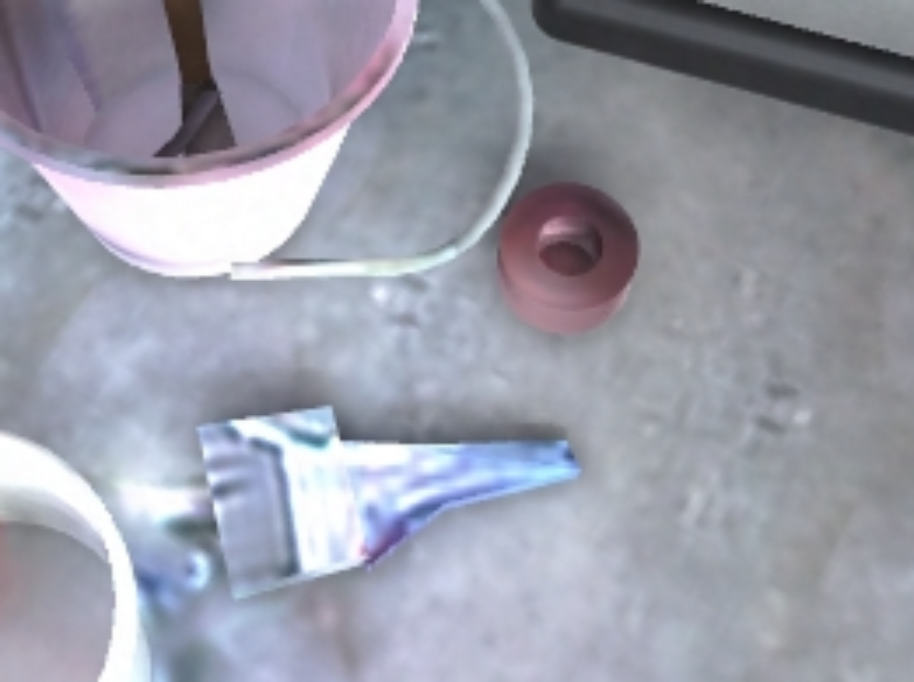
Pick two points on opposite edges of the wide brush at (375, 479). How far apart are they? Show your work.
Actual span ≈ 21.0 cm
Endpoints: (214, 513), (566, 440)
Span in the image = √((566 - 214)² + (513 - 440)²) = 359 px
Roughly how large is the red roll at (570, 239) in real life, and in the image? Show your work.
Actual span ≈ 9.2 cm
Endpoints: (548, 331), (584, 185)
Span in the image = √((584 - 548)² + (331 - 185)²) = 150 px
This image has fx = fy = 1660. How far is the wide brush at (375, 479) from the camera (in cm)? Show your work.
Depth = focal length × actual span / span in the image = 1660 × 21.0 / 359 = 97.1 cm
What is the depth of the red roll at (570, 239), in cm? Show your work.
Depth = focal length × actual span / span in the image = 1660 × 9.2 / 150 = 101.8 cm
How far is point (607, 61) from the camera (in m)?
1.11
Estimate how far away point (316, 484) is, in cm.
95.4
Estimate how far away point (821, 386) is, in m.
1.01
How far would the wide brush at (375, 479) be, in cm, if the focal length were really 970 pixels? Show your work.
Depth = focal length × actual span / span in the image = 970 × 21.0 / 359 = 56.7 cm
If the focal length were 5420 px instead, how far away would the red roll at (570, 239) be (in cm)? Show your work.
Depth = focal length × actual span / span in the image = 5420 × 9.2 / 150 = 332.4 cm
